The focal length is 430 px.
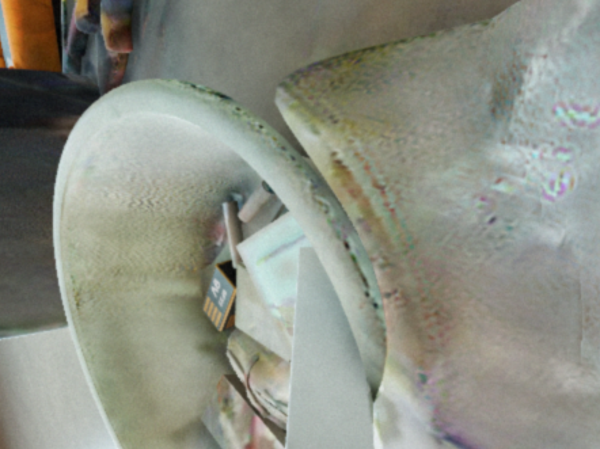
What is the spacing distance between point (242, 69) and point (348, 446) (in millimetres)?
227

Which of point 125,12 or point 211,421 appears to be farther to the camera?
point 125,12

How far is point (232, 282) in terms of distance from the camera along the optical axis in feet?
0.933

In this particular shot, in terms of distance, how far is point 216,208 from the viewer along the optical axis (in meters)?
0.299

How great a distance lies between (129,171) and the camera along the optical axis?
0.824ft

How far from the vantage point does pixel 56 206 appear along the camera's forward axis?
0.855 feet

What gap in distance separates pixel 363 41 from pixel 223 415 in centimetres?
24.1

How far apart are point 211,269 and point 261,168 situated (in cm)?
20.3

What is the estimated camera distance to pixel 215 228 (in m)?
0.309

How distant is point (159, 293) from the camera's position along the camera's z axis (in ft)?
1.029

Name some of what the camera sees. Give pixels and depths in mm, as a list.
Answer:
- orange handled pliers (99, 4): 339 mm

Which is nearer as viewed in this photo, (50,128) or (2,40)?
(50,128)

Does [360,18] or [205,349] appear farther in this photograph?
[205,349]

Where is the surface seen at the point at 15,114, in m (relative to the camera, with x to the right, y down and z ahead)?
(-0.206, -0.079, 0.322)

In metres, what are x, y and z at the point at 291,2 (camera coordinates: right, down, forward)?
(-0.004, -0.116, 0.233)

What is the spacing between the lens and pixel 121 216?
0.278m

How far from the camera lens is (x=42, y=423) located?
92.8 centimetres

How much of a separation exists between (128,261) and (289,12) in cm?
18.8
